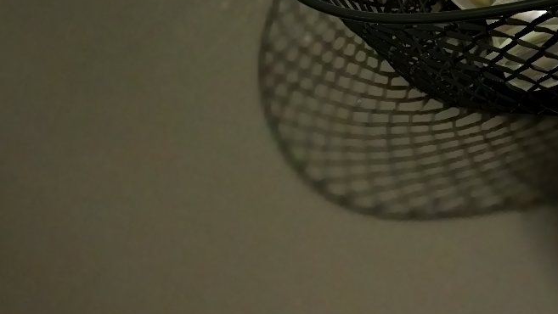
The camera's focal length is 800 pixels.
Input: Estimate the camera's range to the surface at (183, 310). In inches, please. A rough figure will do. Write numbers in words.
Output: Twelve inches
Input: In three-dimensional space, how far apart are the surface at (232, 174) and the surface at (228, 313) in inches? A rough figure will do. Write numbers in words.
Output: Two inches
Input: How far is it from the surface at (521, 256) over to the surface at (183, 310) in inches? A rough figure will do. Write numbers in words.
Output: Five inches
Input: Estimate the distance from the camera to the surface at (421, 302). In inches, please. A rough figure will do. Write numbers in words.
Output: Eleven inches
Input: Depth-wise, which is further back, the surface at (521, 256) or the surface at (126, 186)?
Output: The surface at (126, 186)
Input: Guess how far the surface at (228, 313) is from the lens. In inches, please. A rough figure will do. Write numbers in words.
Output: Twelve inches
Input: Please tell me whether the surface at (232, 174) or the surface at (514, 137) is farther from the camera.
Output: The surface at (232, 174)
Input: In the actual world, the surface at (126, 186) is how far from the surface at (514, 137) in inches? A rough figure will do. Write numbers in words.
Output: Seven inches
